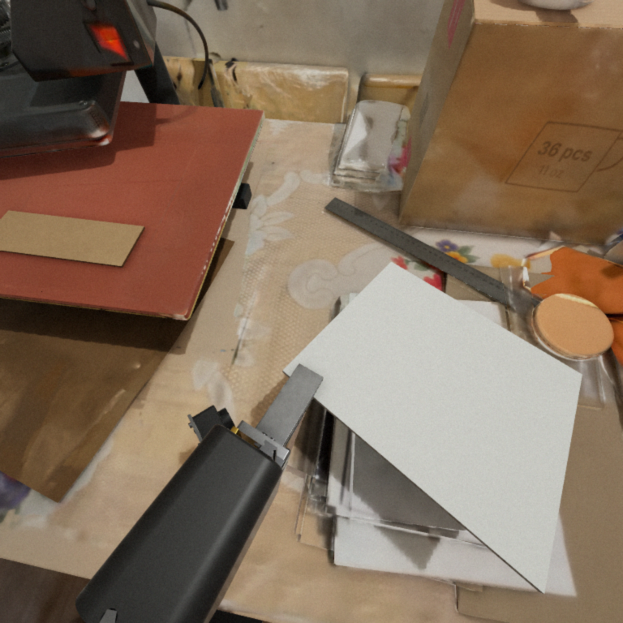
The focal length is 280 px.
From the camera's viewpoint, the closer of the spot at pixel (162, 222) and the plastic wrapped packets @ (381, 160) is the spot at pixel (162, 222).
Between the white square sheet @ (506, 403) and the brown strip @ (112, 247), the one lying at greater depth is the brown strip.
Checking the steel ruler @ (371, 221) against the white rectangular panel @ (343, 502), the farther from the camera turns out to be the steel ruler.
Of the spot at pixel (462, 479) and the spot at pixel (529, 70), the more distant from the viewpoint is the spot at pixel (529, 70).
The white square sheet @ (506, 403) lies at a distance from the steel ruler @ (371, 221) of about 33.8 cm.
From the look of it, the spot at pixel (109, 81) is 39.3 cm from the camera.
The brown strip @ (112, 247) and the white rectangular panel @ (343, 502) are 38.4 cm apart.
